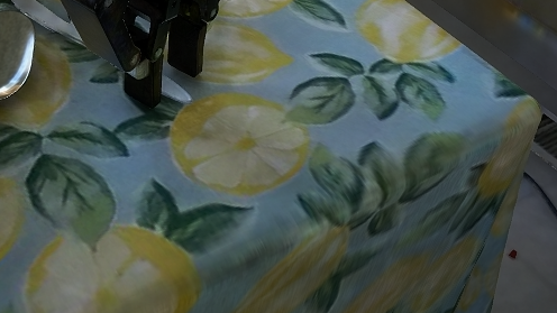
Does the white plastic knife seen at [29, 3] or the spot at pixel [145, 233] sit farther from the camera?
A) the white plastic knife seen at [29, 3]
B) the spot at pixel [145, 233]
A
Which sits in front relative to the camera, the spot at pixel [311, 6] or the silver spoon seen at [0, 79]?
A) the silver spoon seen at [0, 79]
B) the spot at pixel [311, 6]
A
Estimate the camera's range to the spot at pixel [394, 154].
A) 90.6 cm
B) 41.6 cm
B
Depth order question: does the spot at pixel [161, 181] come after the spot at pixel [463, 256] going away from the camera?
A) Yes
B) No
B
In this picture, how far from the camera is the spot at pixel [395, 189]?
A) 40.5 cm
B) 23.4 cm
A
